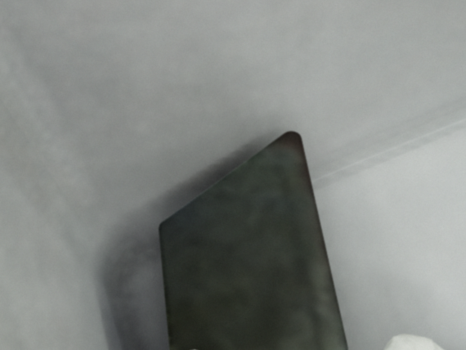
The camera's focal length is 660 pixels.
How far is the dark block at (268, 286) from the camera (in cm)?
13.3
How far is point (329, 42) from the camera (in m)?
0.150
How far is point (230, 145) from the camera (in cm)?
16.6
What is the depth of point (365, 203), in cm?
19.0
